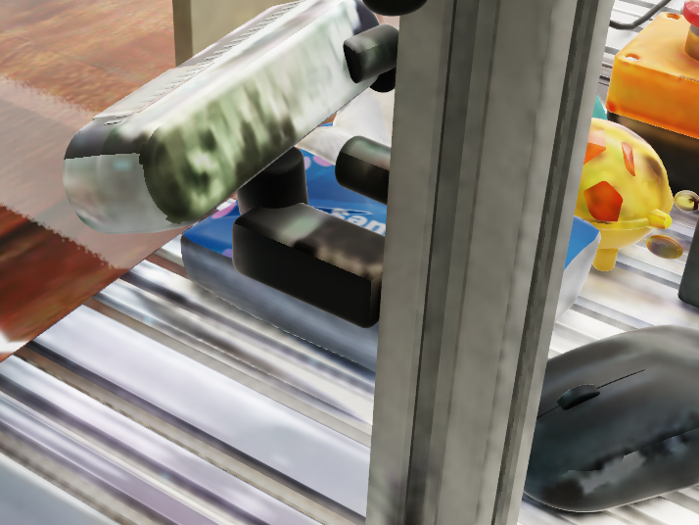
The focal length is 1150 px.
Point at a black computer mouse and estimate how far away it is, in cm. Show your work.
Position in the image: (692, 405)
Edges: (624, 332), (668, 493)
Apparent size = √((668 − 624)² + (493 − 332)²) = 167 px
Actual size ≈ 6.0 cm
Distance = focal length × actual size / apparent size = 1150 × 6.0 / 167 = 41.3 cm
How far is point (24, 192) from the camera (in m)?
0.548
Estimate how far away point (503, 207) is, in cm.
21.4
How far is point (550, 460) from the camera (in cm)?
38.5
